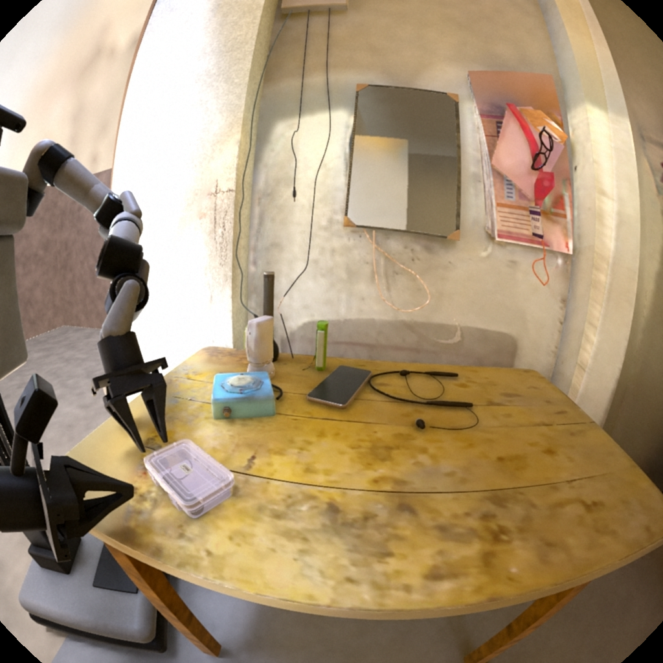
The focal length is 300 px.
Q: distance between the wall mirror at (412, 138) and the translucent plastic box at (197, 493)? Answer in millimetres.
897 millimeters
quick q: the translucent plastic box at (197, 493) farther from cam than the black phone at (342, 382)?
No
What's the z-distance of the black neckband earphones at (454, 403) from the camera? Answer in millimetres.
507 millimeters
From where this photo was taken, how far away is the surface at (267, 311)? Answer in millimetres.
663 millimeters
For the log: distance between the slim green box at (322, 361) and the blue square box at (258, 393)? Answer in millimetres.
209 millimeters
The surface at (101, 423) — depth? Answer in millimetres.
1480 millimeters
